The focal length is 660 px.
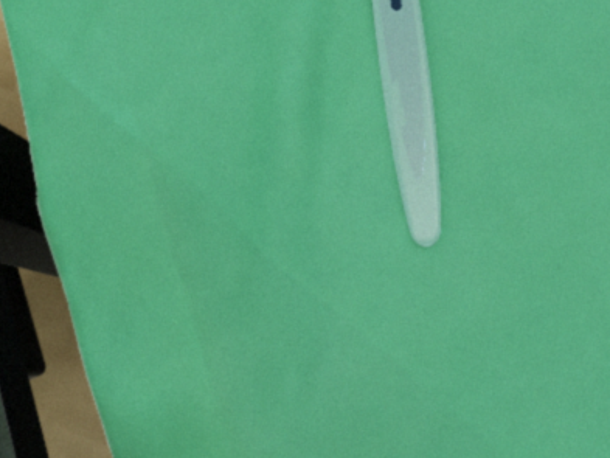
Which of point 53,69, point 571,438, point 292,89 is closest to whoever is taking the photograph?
point 571,438

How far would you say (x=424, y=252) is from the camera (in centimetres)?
22.4

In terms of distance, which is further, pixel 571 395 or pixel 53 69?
pixel 53 69

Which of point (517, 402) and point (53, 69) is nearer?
point (517, 402)

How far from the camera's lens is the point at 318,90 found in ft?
0.781

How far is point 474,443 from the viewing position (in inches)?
8.32

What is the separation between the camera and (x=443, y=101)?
231mm

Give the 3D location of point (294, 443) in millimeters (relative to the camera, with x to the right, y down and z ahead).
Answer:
(-4, 70, 218)

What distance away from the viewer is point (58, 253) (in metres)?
0.237

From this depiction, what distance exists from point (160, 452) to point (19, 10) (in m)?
0.188

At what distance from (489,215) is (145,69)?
0.455 feet

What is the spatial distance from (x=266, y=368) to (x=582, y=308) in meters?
0.103

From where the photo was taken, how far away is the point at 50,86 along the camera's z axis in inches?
10.01

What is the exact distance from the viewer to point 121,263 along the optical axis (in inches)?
9.25

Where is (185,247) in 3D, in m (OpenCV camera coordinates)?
(-0.043, 0.007, 0.234)

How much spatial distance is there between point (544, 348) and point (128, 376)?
5.40 inches

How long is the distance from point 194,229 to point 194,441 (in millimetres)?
73

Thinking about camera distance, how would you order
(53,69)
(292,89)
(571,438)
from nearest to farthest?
(571,438)
(292,89)
(53,69)

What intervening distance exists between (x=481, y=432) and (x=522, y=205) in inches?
2.91

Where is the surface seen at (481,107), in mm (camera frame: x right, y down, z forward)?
(60, -42, 230)

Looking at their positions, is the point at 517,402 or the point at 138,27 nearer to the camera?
the point at 517,402

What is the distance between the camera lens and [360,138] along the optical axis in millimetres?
232

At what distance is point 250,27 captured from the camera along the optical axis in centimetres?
24.9
